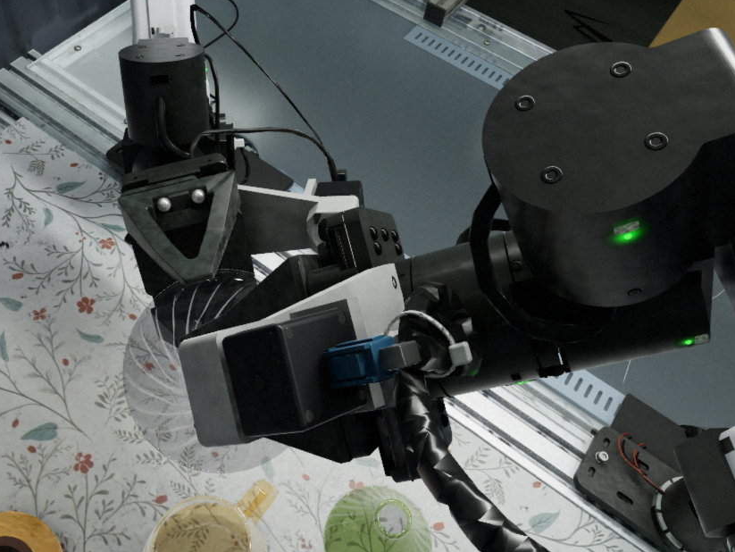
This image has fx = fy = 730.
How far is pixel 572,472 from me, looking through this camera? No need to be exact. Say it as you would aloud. seventy-three centimetres
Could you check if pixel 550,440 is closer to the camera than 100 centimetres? yes
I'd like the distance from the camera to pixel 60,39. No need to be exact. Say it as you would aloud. ninety-six centimetres
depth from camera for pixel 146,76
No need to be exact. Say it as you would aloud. forty-five centimetres
